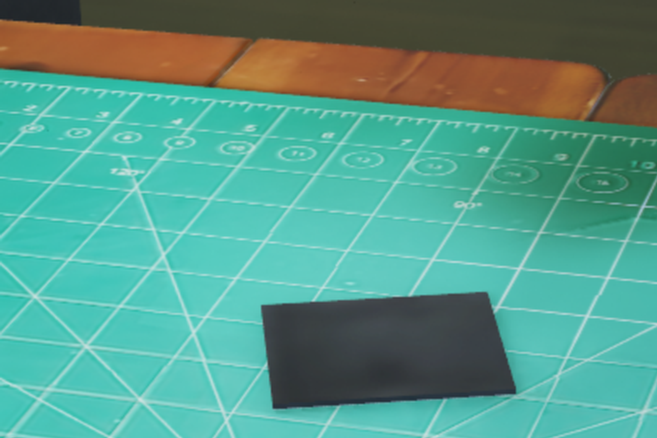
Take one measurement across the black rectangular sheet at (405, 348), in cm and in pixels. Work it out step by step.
Real size: about 6.3 cm
Endpoints: (266, 357), (502, 342)
Apparent size = sqrt((502 - 266)^2 + (357 - 342)^2) = 236 px
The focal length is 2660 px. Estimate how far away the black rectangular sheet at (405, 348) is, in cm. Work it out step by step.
Distance from the camera = focal length * real size / apparent size = 2660 * 6.3 / 236 = 71.0 cm
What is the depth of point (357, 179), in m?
0.813
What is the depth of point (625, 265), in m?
0.755
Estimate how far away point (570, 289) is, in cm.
74.2
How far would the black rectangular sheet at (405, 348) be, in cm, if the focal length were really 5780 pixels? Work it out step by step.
Distance from the camera = focal length * real size / apparent size = 5780 * 6.3 / 236 = 154.3 cm
